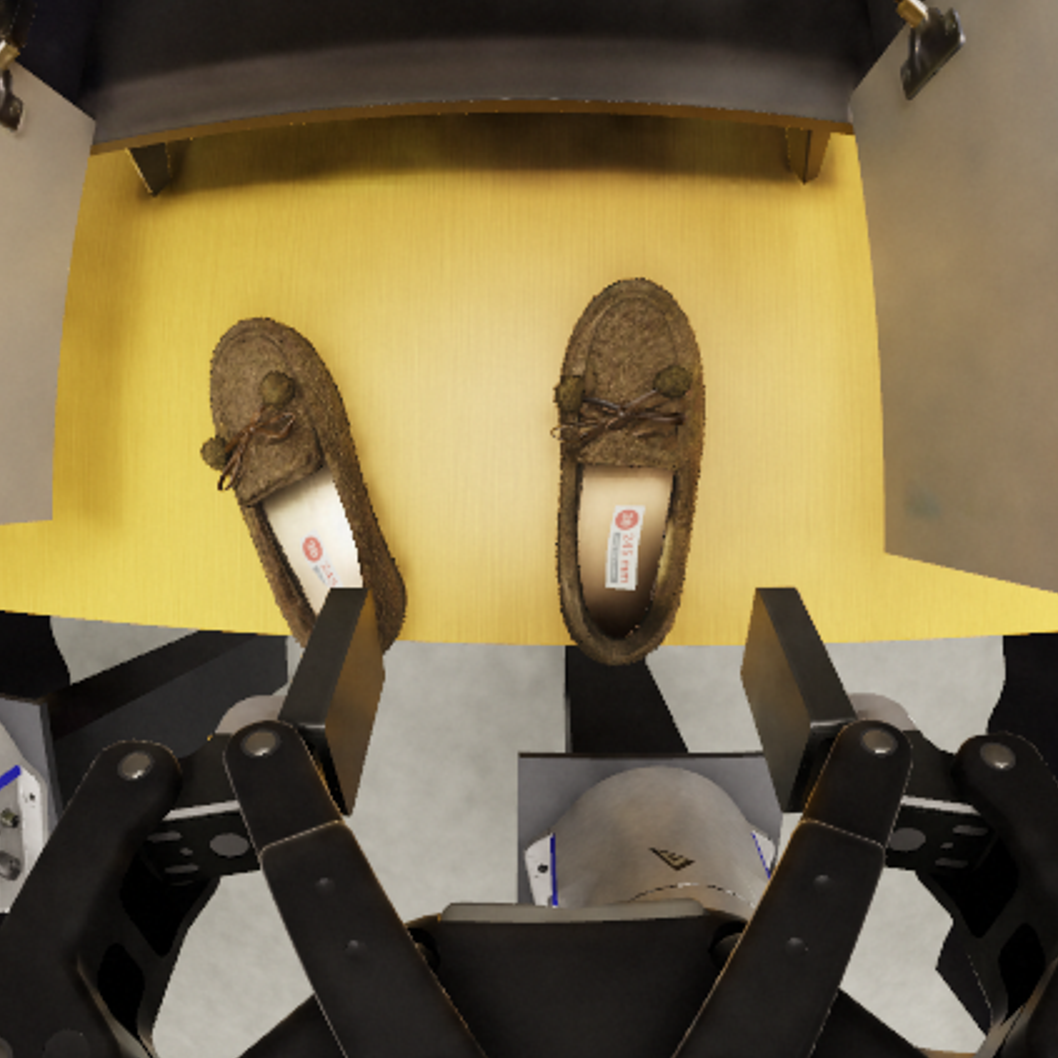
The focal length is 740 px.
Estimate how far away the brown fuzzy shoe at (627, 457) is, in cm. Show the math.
Actual span ≈ 24.0 cm
Endpoints: (627, 278), (627, 662)
Span in pixels = 662 - 278 = 384 px
Distance = focal length · actual span / span in pixels = 740 · 24.0 / 384 = 46.2 cm
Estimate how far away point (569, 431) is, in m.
0.452
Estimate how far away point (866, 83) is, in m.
0.341
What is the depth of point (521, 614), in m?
0.516
